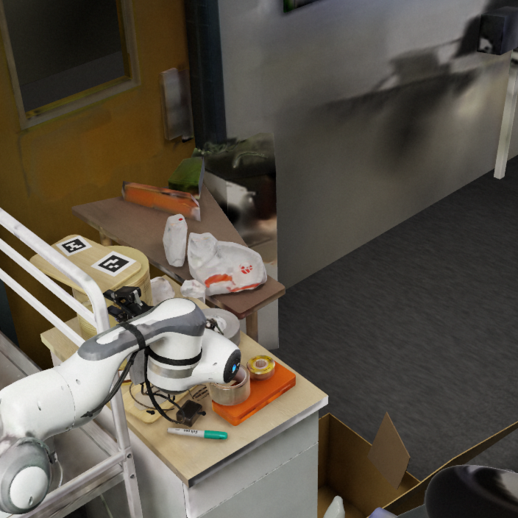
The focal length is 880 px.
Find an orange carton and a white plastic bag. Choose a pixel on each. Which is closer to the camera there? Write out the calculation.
Orange carton: pixel (179, 207), depth ≈ 281.0 cm
White plastic bag: pixel (242, 263), depth ≈ 241.9 cm
Depths: 241.9 < 281.0
Closer: white plastic bag
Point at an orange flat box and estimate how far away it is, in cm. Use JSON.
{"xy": [283, 381], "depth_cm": 202.0}
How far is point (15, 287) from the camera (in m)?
1.952
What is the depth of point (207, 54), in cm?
304.8
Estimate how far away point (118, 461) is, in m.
1.842
